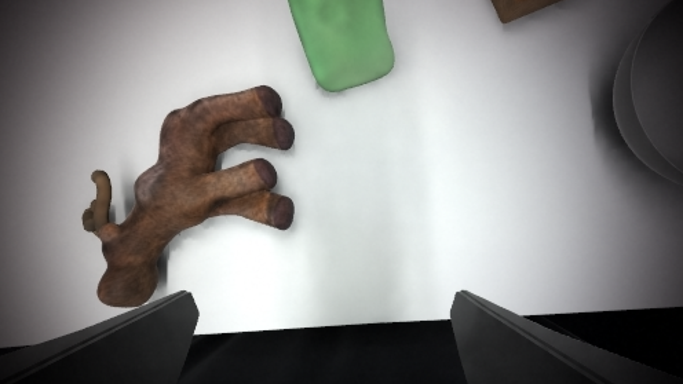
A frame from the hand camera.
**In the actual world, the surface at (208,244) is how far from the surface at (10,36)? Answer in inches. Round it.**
roughly 12 inches

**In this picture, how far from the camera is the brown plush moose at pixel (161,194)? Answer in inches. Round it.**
roughly 13 inches

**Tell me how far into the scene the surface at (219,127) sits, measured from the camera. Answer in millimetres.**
roughly 363 millimetres

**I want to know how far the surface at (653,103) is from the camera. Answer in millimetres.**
roughly 356 millimetres

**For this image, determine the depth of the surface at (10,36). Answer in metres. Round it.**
roughly 0.42 metres

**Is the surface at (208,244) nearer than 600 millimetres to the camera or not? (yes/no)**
yes

